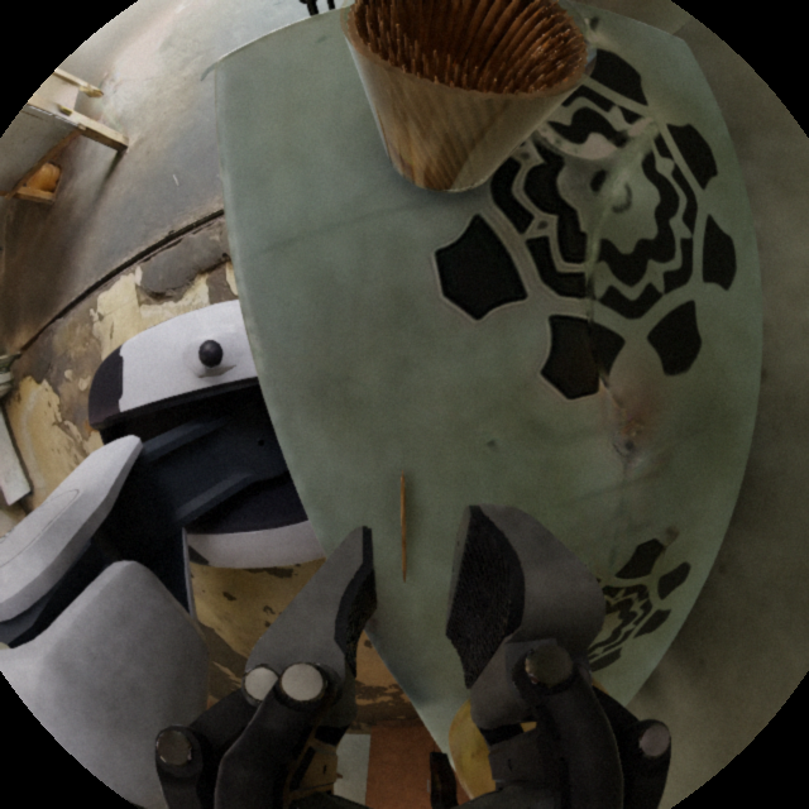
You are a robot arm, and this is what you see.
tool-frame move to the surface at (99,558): 261 millimeters to the left, then 121 millimeters down, then 29 millimeters forward
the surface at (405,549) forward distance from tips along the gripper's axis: 28 millimeters
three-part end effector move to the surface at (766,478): 218 millimeters to the right, then 16 millimeters down, then 13 millimeters forward
